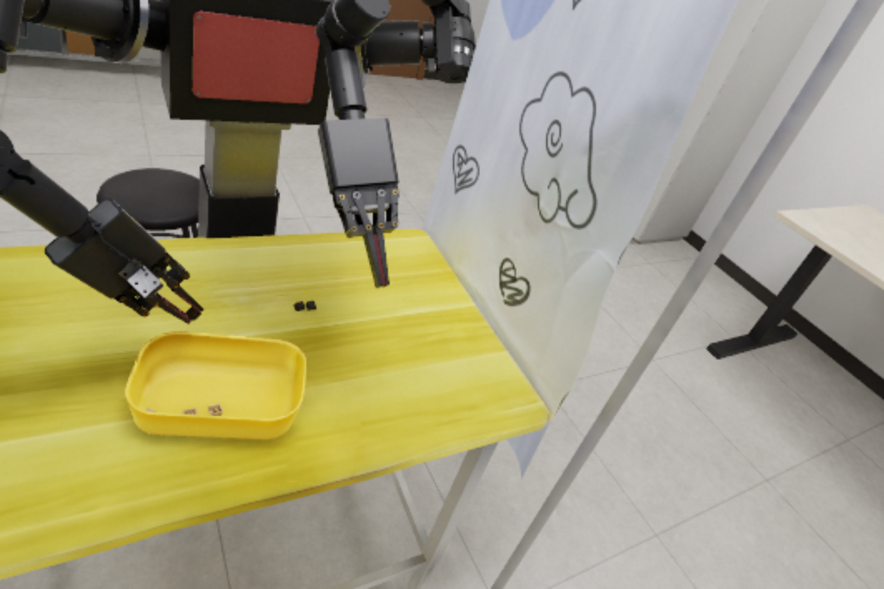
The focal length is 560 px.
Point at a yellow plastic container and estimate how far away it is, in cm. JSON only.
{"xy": [267, 405], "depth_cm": 88.9}
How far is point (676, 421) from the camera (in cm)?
217.8
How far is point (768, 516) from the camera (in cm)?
191.5
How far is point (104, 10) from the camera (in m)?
0.958
